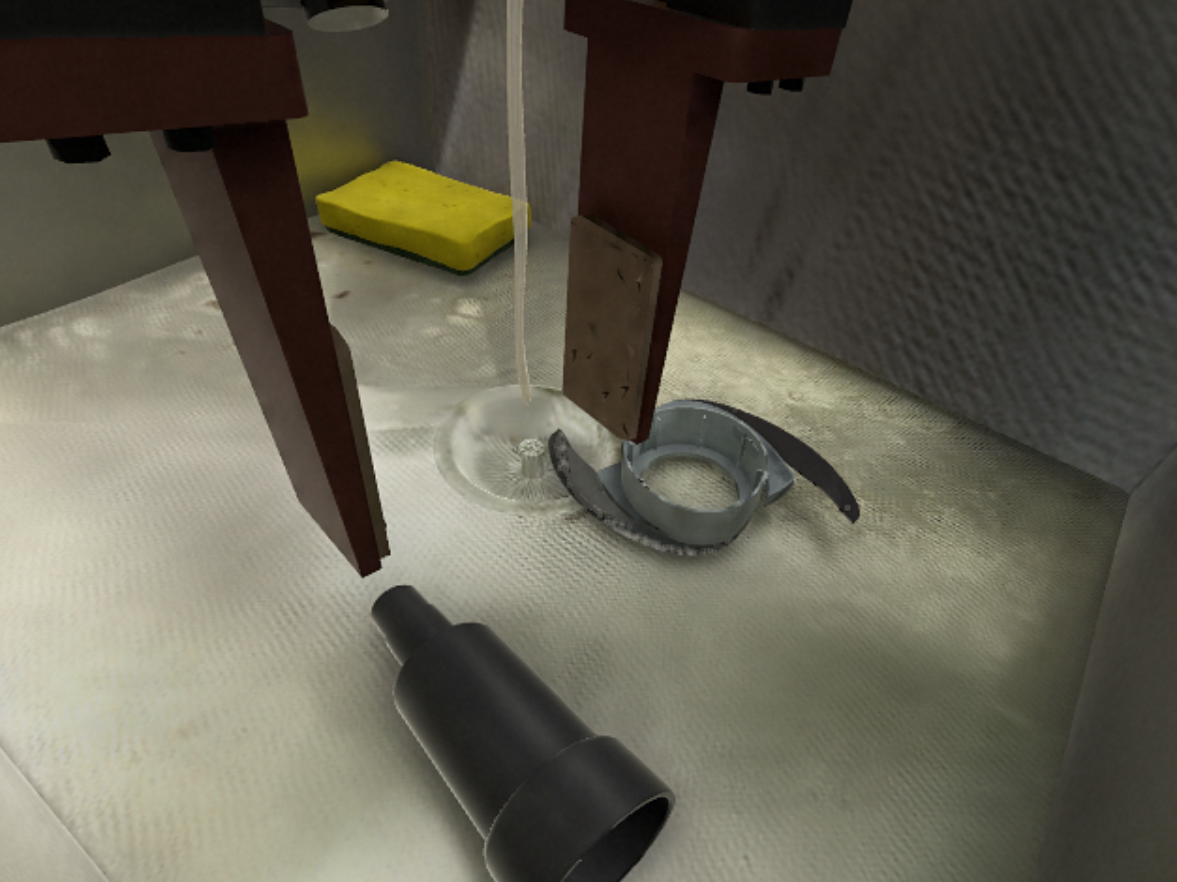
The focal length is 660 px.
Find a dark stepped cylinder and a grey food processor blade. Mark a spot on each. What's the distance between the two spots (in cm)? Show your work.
Dark stepped cylinder: pixel (498, 725), depth ~ 17.3 cm
Grey food processor blade: pixel (744, 449), depth ~ 29.4 cm
Difference across the image ~ 12.3 cm
Depth difference = 29.4 - 17.3 = 12.1 cm
Straight-line distance = sqrt(difference across the image**2 + depth difference**2) = sqrt(12.3**2 + 12.1**2) = 17.3 cm
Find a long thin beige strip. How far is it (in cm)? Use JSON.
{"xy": [519, 158], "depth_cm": 24.5}
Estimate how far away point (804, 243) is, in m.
0.359
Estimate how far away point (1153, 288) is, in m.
0.283
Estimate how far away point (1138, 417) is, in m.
0.310
